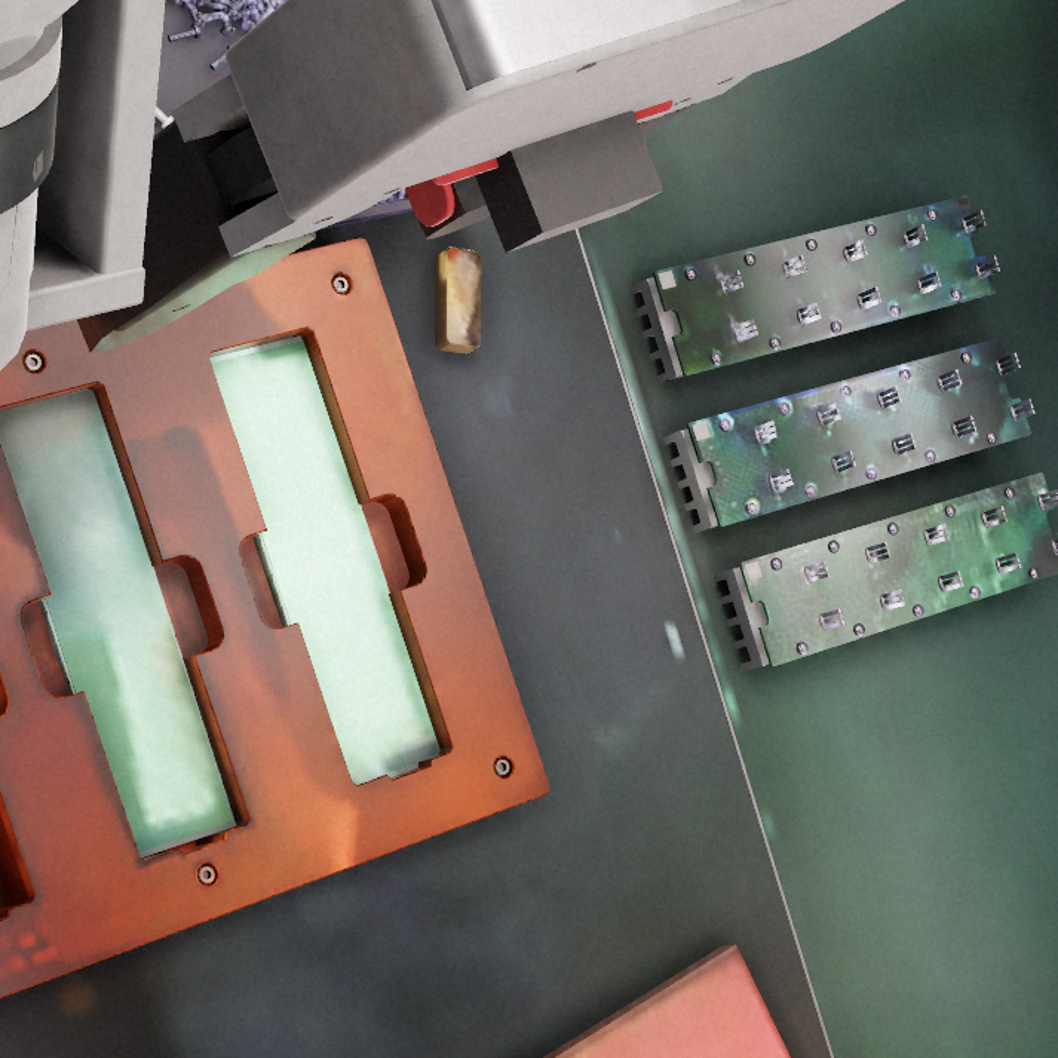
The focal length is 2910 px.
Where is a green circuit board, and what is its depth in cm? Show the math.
Pixel: (882, 572)
Edges: (882, 521), (913, 621)
Size in pixels = √((913 − 882)² + (621 − 521)²) = 105 px
True size ≈ 4.2 cm
Distance = focal length × true size ÷ size in pixels = 2910 × 4.2 ÷ 105 = 116.4 cm
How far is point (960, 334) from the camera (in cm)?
123.4
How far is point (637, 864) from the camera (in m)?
1.117
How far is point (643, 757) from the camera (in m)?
1.125
